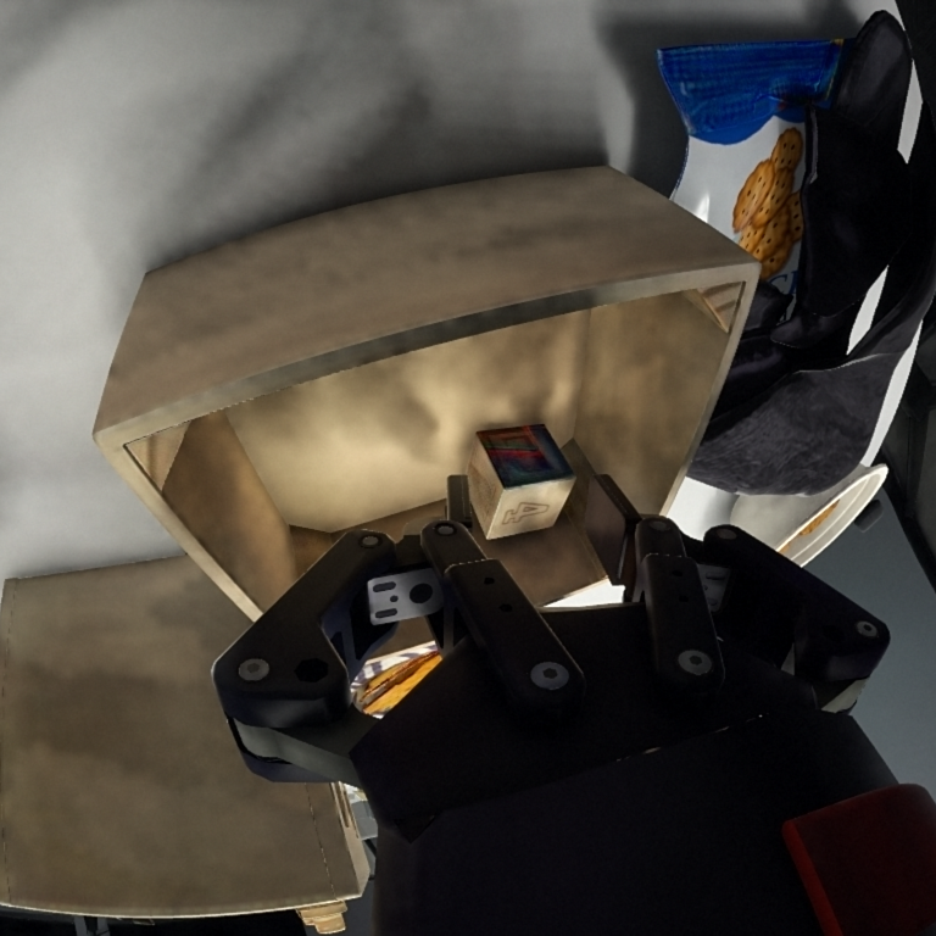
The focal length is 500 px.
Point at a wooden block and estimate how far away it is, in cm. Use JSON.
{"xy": [528, 479], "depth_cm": 16.9}
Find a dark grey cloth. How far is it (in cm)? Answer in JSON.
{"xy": [789, 369], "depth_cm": 15.3}
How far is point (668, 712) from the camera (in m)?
0.068
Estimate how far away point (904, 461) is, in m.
0.881
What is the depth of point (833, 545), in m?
1.339
